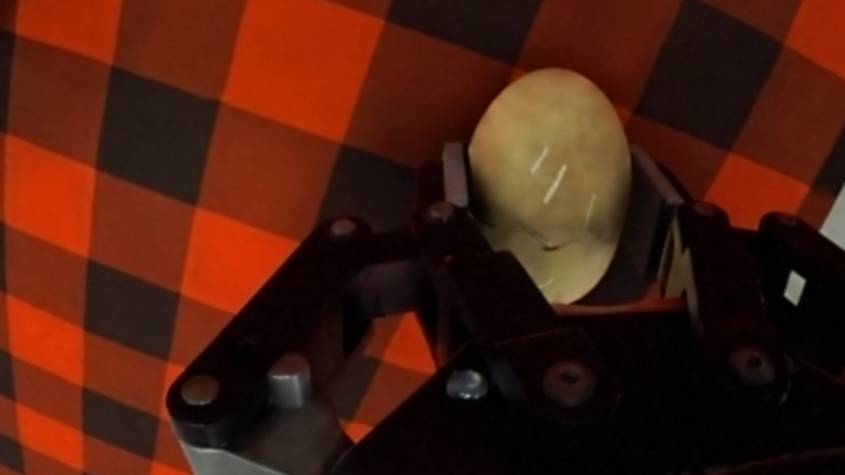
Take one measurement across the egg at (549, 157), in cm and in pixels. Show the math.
True size ≈ 4.2 cm
Edge pixels: (540, 70), (559, 245)
Size in pixels = √((559 − 540)² + (245 − 70)²) = 176 px
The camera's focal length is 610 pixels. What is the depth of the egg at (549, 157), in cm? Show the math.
Depth = focal length × true size ÷ size in pixels = 610 × 4.2 ÷ 176 = 14.6 cm
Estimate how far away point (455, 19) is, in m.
0.17
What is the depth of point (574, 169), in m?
0.13
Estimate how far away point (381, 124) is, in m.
0.18
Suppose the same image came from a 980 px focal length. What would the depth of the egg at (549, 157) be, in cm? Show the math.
Depth = focal length × true size ÷ size in pixels = 980 × 4.2 ÷ 176 = 23.4 cm
